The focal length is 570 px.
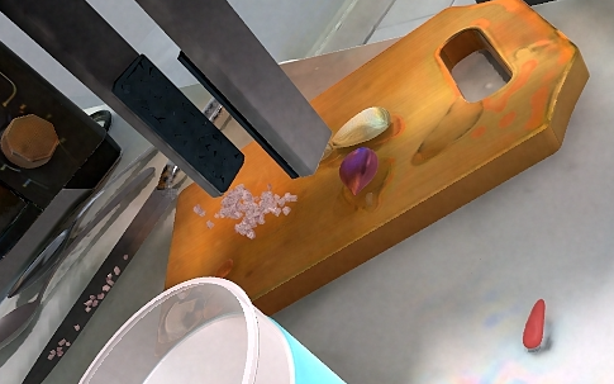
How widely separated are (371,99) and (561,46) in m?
0.100

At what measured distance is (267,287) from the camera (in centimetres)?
25.3

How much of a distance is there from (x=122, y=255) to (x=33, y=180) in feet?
0.546

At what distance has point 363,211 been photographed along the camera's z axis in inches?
9.63

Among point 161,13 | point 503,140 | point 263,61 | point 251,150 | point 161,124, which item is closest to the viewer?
point 161,13

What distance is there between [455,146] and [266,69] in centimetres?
9.9

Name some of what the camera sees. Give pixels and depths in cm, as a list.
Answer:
- small red scrap (536,312): 17.5 cm
- plump garlic clove (366,129): 27.0 cm
- metal spoon (6,326): 44.0 cm
- large kitchen knife (84,308): 38.1 cm
- grey spoon (32,279): 45.6 cm
- small whole purple shallot (358,171): 24.6 cm

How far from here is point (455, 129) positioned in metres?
0.241

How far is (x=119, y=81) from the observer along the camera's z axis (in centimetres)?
18.4

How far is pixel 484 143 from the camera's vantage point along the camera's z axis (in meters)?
0.224

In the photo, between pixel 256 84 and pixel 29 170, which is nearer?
pixel 256 84

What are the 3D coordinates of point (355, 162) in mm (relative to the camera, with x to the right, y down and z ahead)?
(21, -13, 249)

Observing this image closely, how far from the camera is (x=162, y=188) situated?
419 millimetres

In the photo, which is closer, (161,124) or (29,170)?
(161,124)

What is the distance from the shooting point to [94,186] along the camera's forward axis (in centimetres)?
54.2

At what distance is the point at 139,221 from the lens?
410 millimetres

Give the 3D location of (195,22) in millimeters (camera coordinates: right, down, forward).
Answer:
(-29, -45, 152)

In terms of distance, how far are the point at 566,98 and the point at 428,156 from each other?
0.192 ft
